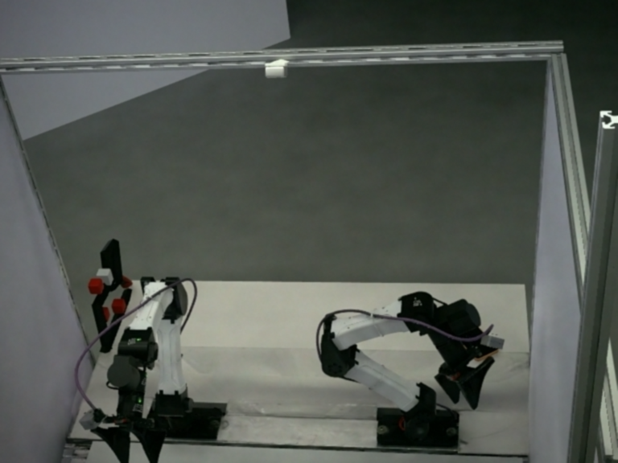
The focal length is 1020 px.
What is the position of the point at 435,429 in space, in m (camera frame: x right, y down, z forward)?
(0.317, 0.497, 2.566)

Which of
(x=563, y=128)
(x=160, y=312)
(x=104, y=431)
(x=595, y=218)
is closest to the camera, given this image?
(x=595, y=218)

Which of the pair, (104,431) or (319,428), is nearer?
(104,431)

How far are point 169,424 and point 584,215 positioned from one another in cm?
135.4

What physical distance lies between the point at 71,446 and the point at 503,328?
1.210m

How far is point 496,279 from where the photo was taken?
412.4 cm

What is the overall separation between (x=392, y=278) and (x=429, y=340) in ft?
4.455

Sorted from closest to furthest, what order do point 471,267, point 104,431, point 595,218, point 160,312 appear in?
1. point 595,218
2. point 104,431
3. point 160,312
4. point 471,267

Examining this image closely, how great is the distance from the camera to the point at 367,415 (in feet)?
8.703

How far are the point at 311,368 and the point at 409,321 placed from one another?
23.60 inches

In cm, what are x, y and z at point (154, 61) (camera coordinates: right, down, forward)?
(-34.1, -37.4, 225.4)

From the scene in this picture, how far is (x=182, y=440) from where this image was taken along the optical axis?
265.2cm

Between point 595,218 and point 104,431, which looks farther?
point 104,431

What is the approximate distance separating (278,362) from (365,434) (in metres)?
0.349

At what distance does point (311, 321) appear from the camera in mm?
2938

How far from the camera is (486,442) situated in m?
2.548

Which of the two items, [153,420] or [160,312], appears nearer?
[160,312]

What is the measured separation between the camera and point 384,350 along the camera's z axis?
282.3 cm

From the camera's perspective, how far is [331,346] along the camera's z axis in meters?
2.356

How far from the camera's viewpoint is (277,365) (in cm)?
281.8

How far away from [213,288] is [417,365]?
2.260ft

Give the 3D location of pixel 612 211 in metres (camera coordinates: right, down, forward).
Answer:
(0.310, -0.021, 1.045)

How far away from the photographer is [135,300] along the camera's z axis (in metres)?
3.079
